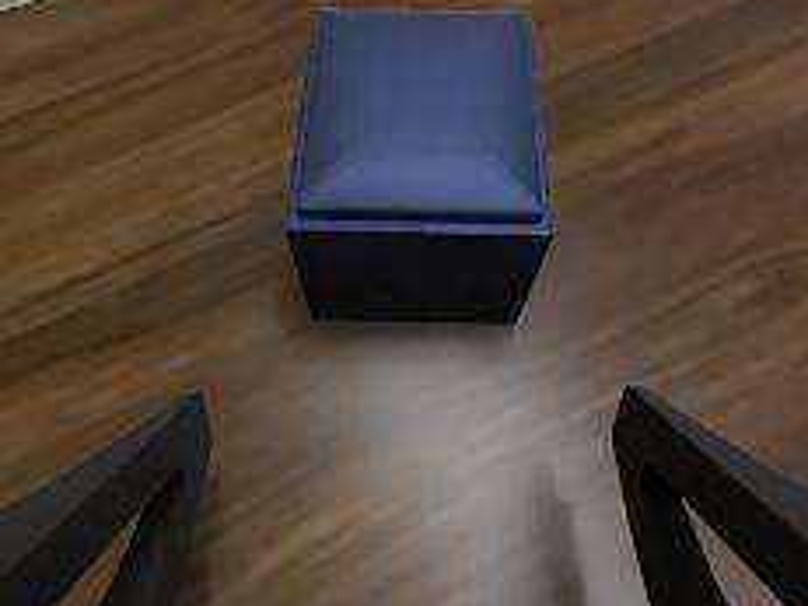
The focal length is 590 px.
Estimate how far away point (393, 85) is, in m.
0.13
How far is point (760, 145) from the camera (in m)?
0.19
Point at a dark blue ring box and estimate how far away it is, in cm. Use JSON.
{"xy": [428, 113], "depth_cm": 12.9}
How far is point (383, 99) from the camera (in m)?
0.13
